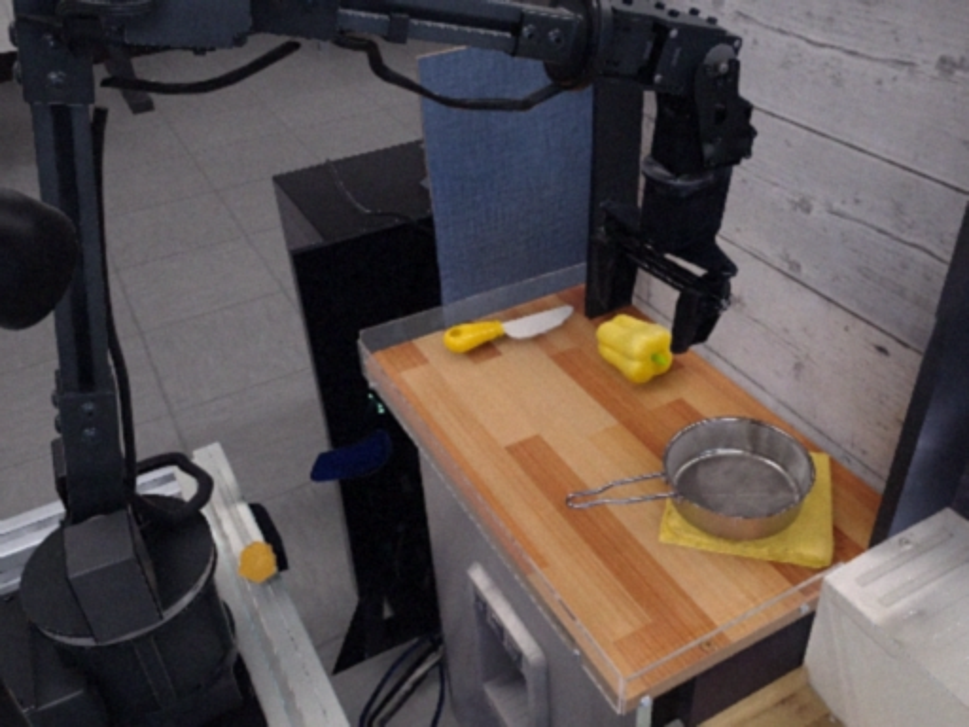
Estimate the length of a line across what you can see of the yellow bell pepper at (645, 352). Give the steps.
Actual span ≈ 6.0 cm
Endpoints: (612, 320), (664, 371)
Apparent span = √((664 - 612)² + (371 - 320)²) = 73 px
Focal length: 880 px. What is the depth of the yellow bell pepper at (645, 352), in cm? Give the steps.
Depth = focal length × actual span / apparent span = 880 × 6.0 / 73 = 72.3 cm
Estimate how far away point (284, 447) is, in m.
1.49
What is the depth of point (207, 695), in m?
0.48
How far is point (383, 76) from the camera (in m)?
0.39
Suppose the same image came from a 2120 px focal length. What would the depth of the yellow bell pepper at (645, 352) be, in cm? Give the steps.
Depth = focal length × actual span / apparent span = 2120 × 6.0 / 73 = 174.2 cm
